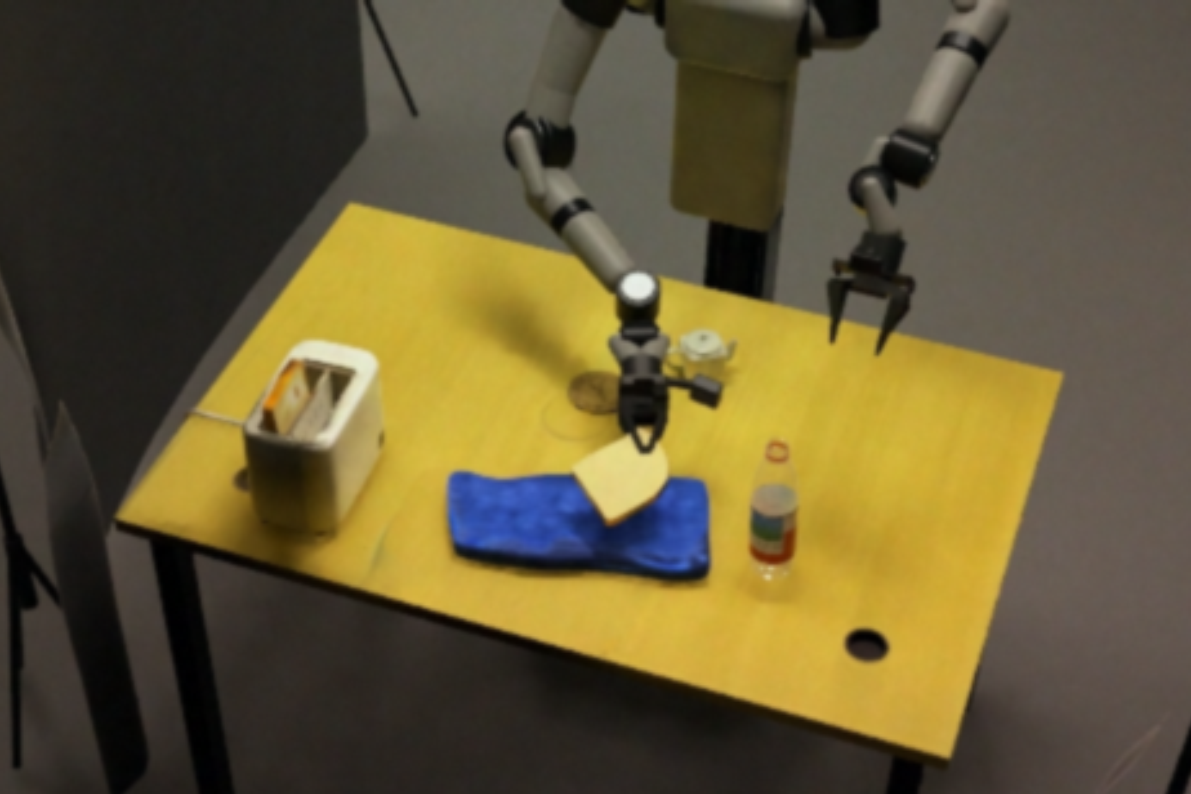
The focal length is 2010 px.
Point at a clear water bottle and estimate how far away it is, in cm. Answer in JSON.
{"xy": [766, 496], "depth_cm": 259.3}
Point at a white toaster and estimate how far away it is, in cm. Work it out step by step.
Position in the image: (349, 447)
Edge pixels: (292, 528), (334, 342)
Size in the image = √((334 − 292)² + (528 − 342)²) = 191 px
Physical size ≈ 26.4 cm
Distance = focal length × physical size / size in the image = 2010 × 26.4 / 191 = 277.8 cm
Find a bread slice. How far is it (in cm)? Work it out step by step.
Position in the image: (627, 491)
Edge pixels: (588, 498), (665, 452)
Size in the image = √((665 − 588)² + (498 − 452)²) = 90 px
Physical size ≈ 12.2 cm
Distance = focal length × physical size / size in the image = 2010 × 12.2 / 90 = 272.5 cm
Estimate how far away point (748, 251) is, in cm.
326.8
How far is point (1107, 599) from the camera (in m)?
3.70
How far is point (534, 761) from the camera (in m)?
3.40
